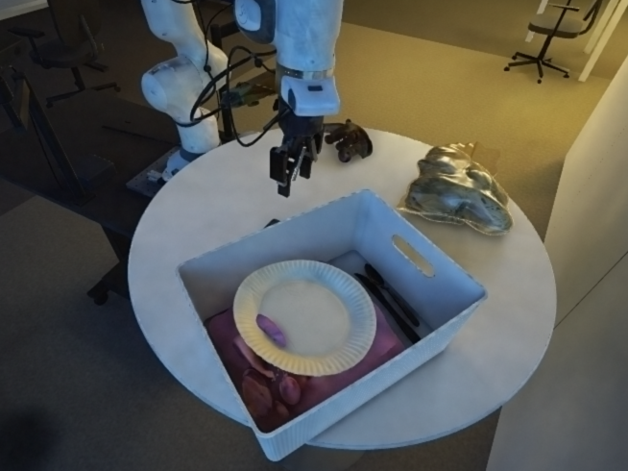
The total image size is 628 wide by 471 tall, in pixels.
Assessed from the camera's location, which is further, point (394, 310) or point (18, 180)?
point (18, 180)

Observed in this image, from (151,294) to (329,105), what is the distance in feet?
1.60

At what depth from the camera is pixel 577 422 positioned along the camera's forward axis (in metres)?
1.01

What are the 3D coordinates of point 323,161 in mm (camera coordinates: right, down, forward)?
(24, -204, 1064)

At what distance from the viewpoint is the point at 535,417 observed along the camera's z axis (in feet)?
4.24

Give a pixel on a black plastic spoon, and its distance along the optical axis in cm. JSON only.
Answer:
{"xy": [374, 276], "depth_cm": 77.9}

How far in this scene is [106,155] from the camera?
1.39 m

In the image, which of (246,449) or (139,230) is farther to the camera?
(246,449)

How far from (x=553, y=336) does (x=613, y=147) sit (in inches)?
41.24

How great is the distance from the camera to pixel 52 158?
1360mm

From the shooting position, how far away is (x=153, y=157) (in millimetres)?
1389

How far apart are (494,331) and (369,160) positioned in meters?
0.56

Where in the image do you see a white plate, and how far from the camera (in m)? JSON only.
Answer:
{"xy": [334, 338], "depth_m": 0.579}

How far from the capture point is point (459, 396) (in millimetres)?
623

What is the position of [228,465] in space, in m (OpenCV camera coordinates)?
(-0.342, 0.911, 1.480)

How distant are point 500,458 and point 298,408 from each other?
1272 millimetres

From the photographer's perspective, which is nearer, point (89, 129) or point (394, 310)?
point (394, 310)

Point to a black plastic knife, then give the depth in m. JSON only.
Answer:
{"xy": [407, 328], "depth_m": 0.698}

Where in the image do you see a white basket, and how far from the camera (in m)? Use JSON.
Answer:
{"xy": [356, 223], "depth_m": 0.776}

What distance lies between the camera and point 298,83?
21.51 inches

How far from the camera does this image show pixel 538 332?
0.72 meters
